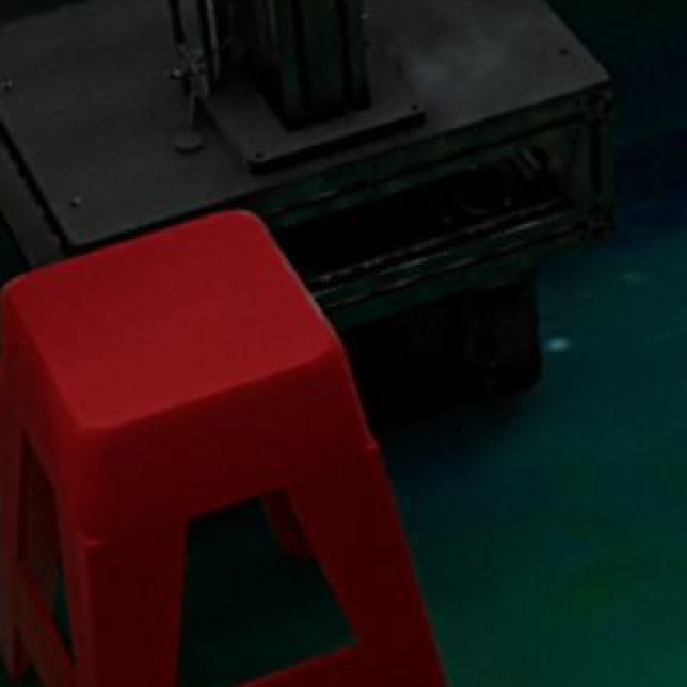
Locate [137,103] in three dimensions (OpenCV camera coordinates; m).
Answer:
(-0.187, -0.218, 2.652)

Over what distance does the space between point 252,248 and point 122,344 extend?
150 millimetres

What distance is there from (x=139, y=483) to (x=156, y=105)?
0.50 metres

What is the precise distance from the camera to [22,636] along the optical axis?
2596 millimetres

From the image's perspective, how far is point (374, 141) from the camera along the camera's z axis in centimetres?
257.9

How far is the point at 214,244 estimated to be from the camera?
2406 millimetres

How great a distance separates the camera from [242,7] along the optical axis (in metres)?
2.57

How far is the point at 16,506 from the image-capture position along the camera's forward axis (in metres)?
2.50

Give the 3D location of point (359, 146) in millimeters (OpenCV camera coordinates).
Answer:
(14, -174, 2576)

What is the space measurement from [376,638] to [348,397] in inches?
9.54

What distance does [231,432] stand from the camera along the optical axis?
2.28m

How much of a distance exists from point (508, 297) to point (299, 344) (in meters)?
0.56

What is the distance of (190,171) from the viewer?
2567 millimetres

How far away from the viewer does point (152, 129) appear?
103.16 inches

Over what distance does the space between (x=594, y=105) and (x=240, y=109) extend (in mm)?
320

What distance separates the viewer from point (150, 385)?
7.476ft

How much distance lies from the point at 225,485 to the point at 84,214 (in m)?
0.34

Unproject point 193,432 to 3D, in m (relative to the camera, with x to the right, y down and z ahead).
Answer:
(-0.116, 0.068, 2.267)
